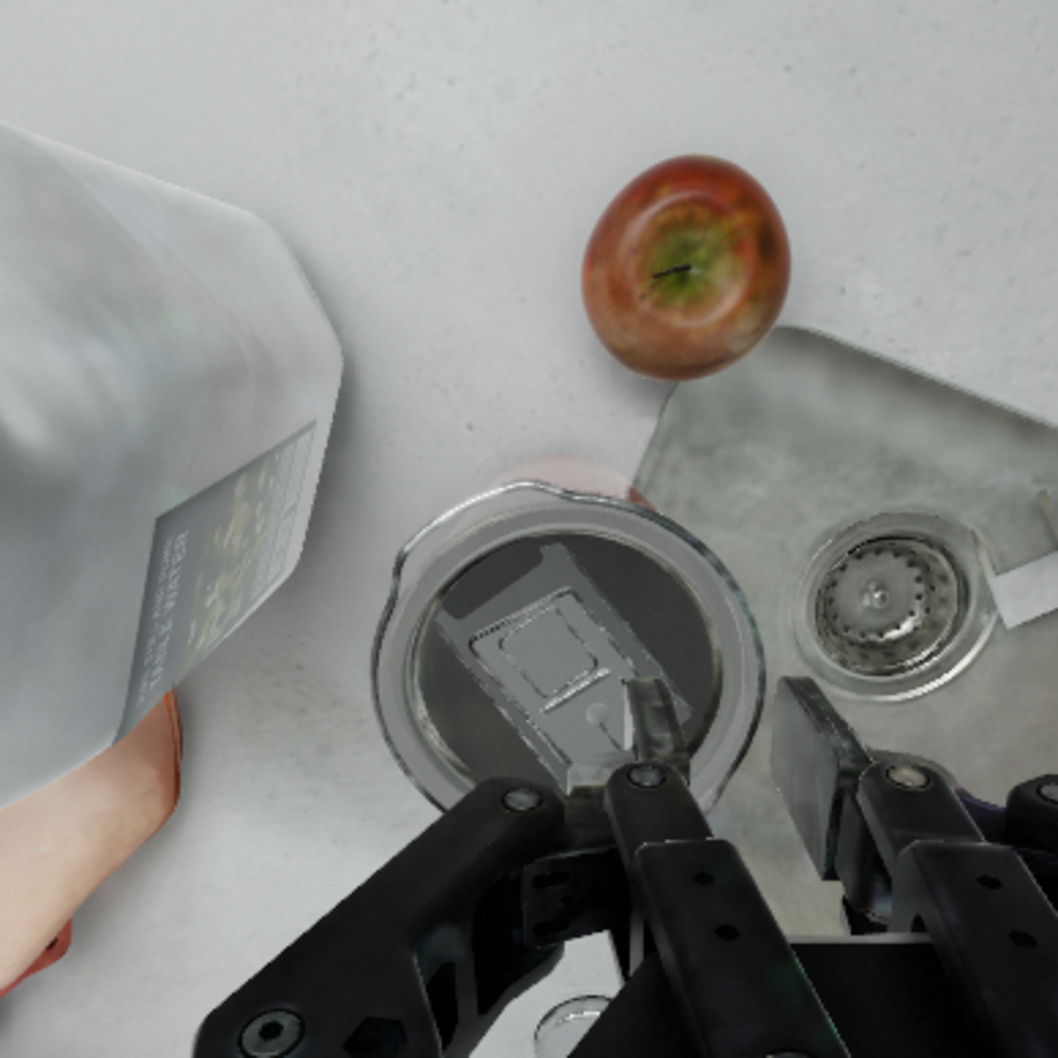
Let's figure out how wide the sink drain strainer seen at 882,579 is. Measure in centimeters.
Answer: 8.1 cm, roughly.
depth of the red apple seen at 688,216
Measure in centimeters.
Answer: Depth: 24.4 cm.
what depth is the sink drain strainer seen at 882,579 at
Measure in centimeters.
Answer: Approximately 51.7 cm.
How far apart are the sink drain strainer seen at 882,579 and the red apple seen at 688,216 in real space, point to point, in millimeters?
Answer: Approximately 335 mm.
